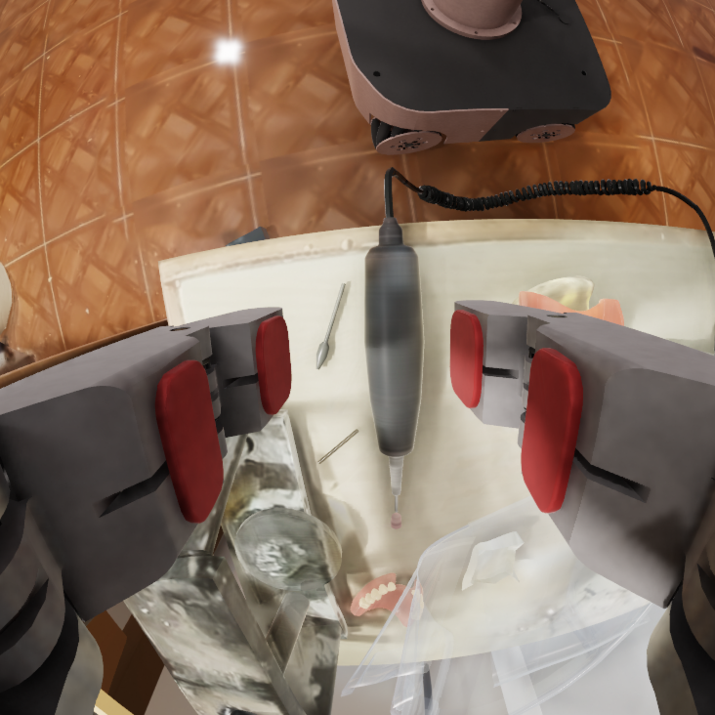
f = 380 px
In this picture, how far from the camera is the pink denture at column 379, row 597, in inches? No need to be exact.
9 inches.

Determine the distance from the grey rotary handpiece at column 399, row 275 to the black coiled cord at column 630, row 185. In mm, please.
219 millimeters.

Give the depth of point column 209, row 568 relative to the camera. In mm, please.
108 millimeters.

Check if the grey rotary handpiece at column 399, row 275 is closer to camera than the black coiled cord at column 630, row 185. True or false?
True.

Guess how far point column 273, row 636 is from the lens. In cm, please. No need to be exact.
17 centimeters.

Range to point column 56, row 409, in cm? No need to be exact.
4 centimeters.

